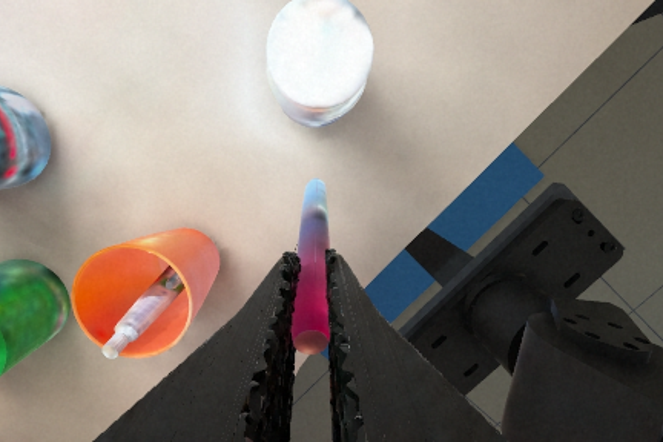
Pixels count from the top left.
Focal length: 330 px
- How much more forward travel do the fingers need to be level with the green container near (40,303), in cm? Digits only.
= 9.7
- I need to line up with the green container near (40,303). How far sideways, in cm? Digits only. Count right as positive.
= -22.1
